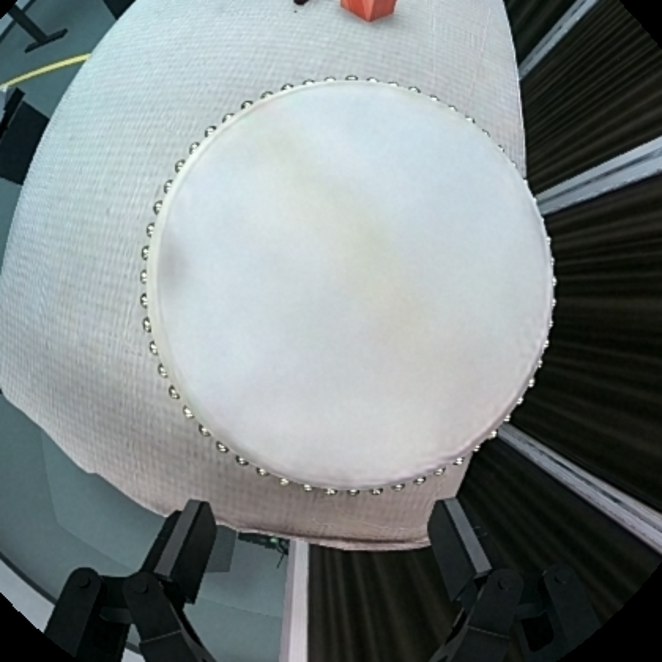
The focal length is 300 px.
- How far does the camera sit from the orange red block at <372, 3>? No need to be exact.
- Around 18 centimeters.
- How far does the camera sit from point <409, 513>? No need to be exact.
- Around 27 centimeters.
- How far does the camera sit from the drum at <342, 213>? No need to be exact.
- Around 11 centimeters.
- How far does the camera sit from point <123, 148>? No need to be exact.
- Around 21 centimeters.
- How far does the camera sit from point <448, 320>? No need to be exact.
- Around 11 centimeters.
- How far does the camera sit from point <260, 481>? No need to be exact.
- Around 25 centimeters.
